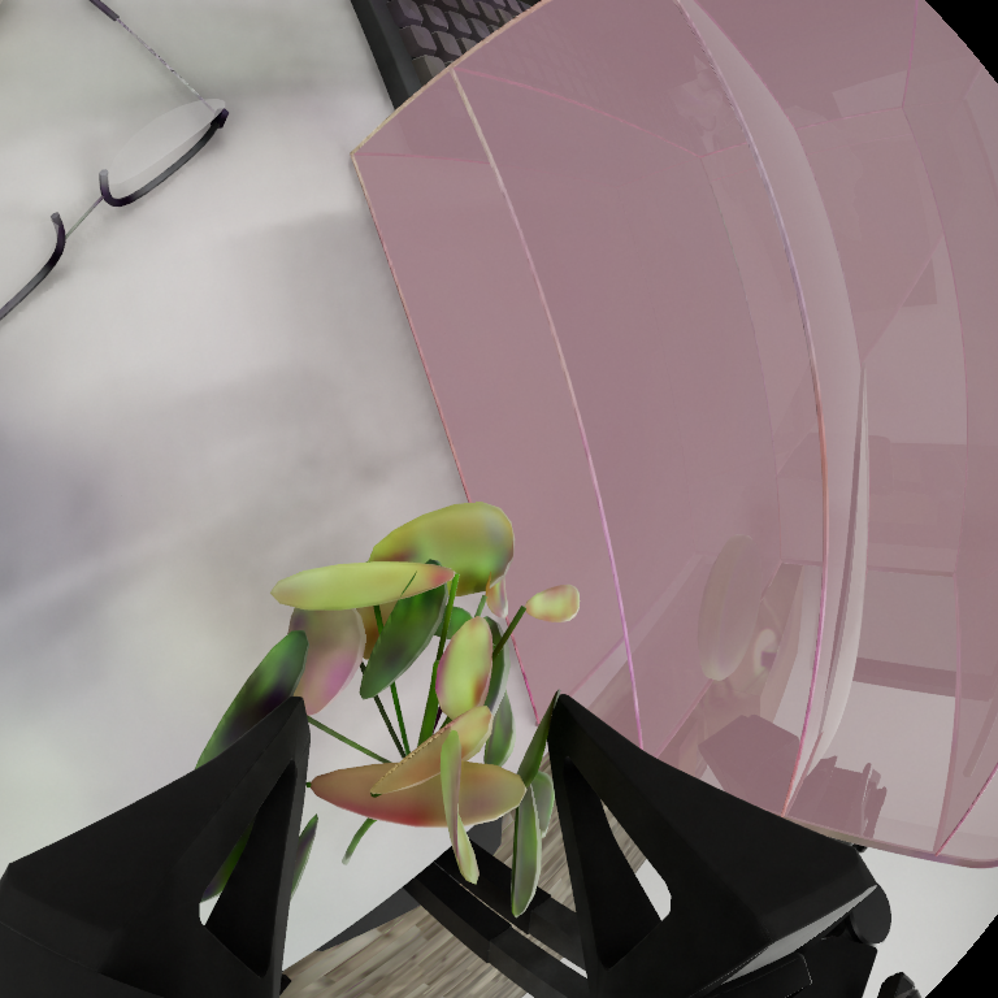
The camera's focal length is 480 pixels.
EE-frame vertical error the black rimmed eyeglasses: Up by 12 cm
lateral move to align with the black rimmed eyeglasses: Left by 11 cm
end effector to the black rimmed eyeglasses axial: 3 cm
